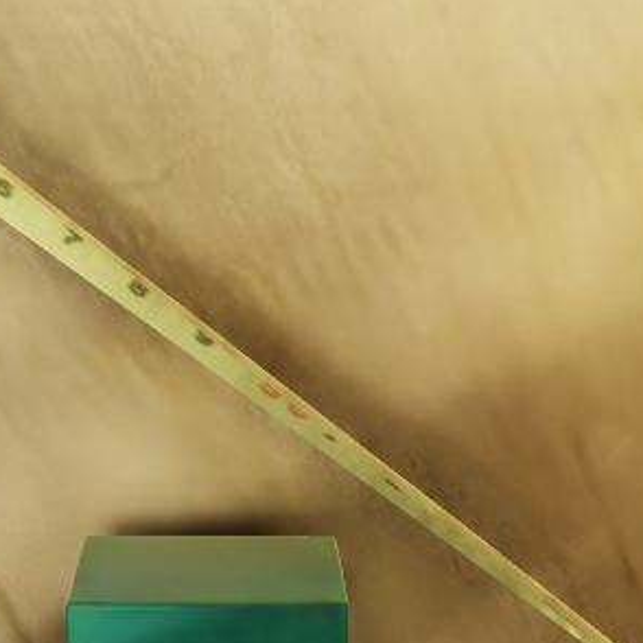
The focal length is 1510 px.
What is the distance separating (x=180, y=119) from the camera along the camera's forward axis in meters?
0.187

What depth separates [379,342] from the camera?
0.194 meters

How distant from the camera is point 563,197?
19.1 centimetres

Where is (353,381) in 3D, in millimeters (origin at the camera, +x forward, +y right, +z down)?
(195, 4, 8)

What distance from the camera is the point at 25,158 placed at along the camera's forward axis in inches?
7.37

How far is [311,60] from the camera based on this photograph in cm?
18.6

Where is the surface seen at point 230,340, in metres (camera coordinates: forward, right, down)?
(0.193, -0.012, 0.002)

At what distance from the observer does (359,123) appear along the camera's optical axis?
0.617 feet

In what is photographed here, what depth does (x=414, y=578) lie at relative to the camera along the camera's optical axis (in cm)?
20.0

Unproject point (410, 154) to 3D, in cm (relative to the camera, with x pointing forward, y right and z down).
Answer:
(18.9, 1.1, -2.0)

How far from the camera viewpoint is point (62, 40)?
0.606ft

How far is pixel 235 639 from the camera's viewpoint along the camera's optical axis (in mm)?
167
